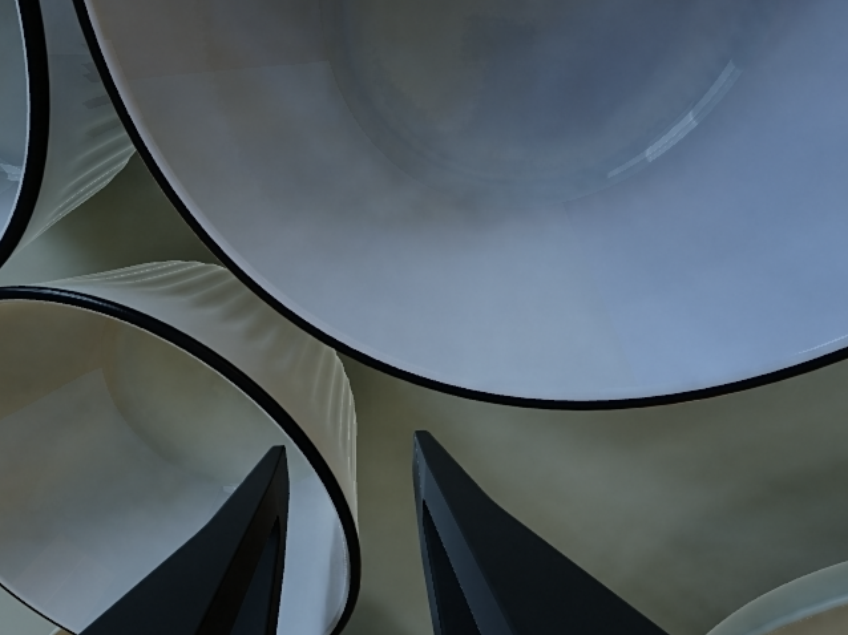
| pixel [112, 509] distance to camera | 150 millimetres |
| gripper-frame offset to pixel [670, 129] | 66 millimetres to the right, 72 millimetres up, 14 millimetres forward |
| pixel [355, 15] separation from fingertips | 99 millimetres |
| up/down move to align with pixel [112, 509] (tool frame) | 44 millimetres down |
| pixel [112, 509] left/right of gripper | left |
